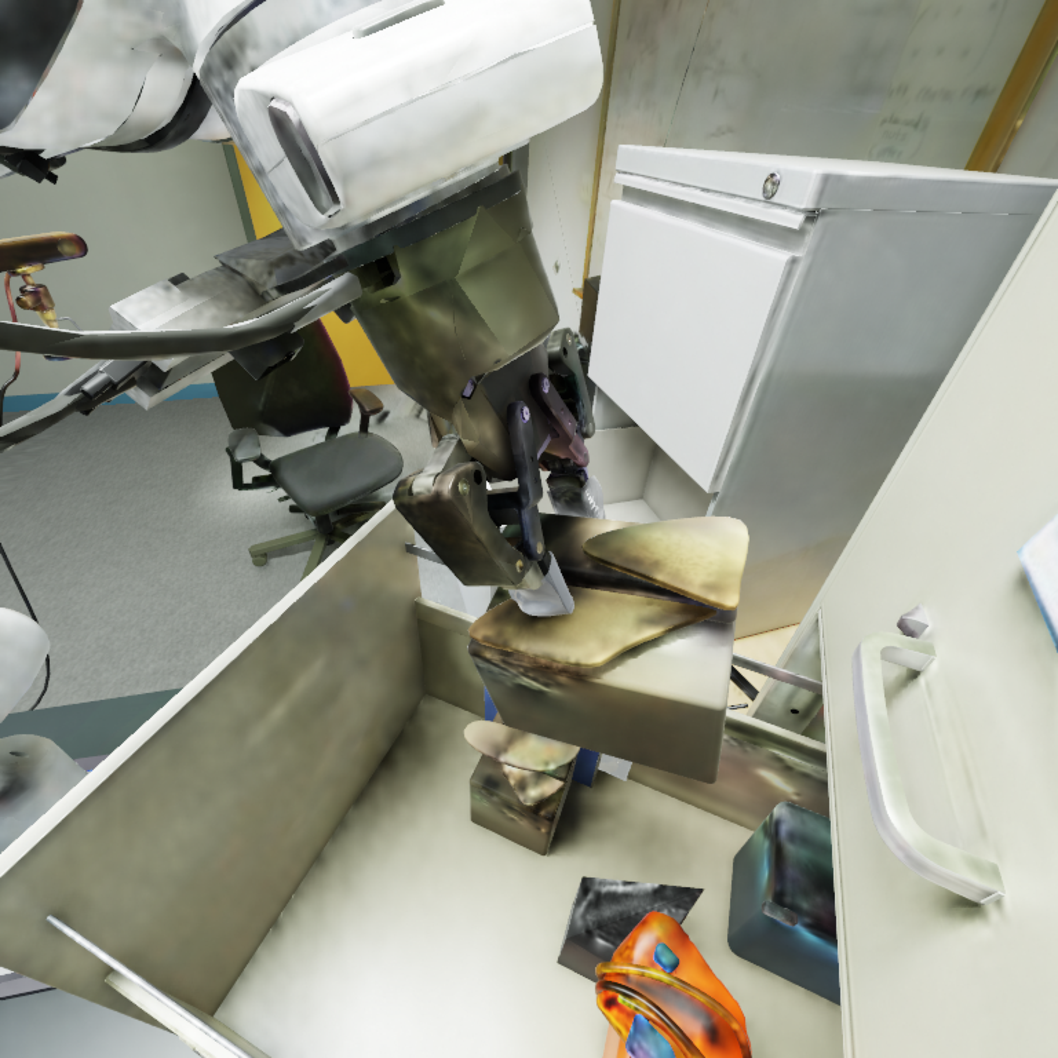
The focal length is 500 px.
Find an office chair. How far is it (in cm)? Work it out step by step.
Location: (314, 481)
Edge pixels: (231, 477), (367, 429)
Apparent size = sqrt((367 - 231)^2 + (477 - 429)^2) = 144 px
Actual size ≈ 57.2 cm
Depth = focal length * actual size / apparent size = 500 * 57.2 / 144 = 198.6 cm
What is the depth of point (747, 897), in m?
0.428
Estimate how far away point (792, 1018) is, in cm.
41.5
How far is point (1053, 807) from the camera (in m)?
0.132
